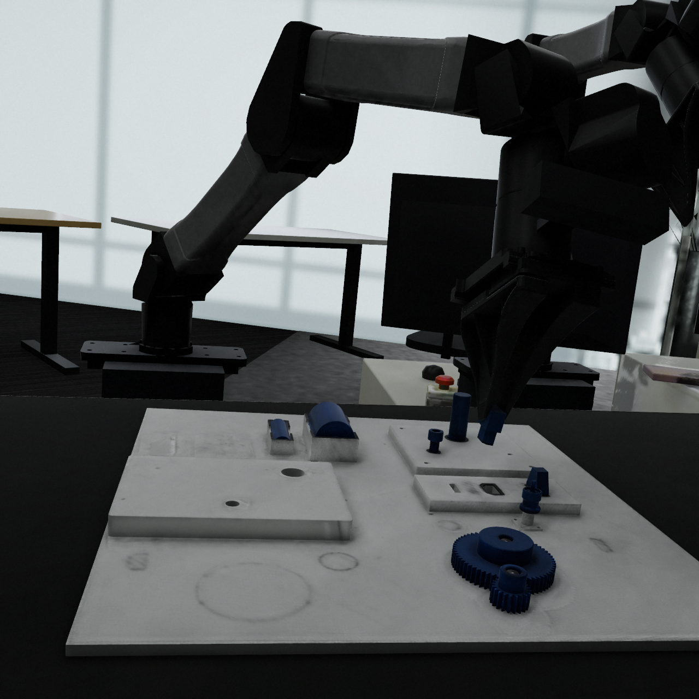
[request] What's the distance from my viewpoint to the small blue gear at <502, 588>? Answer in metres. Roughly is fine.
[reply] Around 0.42 meters.
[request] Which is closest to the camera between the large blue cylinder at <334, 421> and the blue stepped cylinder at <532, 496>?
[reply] The blue stepped cylinder.
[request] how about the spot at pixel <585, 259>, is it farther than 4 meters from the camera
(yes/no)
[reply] No.
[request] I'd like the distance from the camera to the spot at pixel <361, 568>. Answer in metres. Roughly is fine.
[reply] Around 0.45 meters.
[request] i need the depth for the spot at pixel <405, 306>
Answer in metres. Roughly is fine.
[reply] Around 1.96 meters.
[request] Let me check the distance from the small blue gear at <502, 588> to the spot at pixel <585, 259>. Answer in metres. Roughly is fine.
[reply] Around 1.50 meters.
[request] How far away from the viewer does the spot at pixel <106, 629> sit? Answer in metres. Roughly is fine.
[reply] Around 0.37 meters.
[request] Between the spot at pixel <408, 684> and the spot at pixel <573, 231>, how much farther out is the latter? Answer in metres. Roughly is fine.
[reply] Around 1.45 meters.
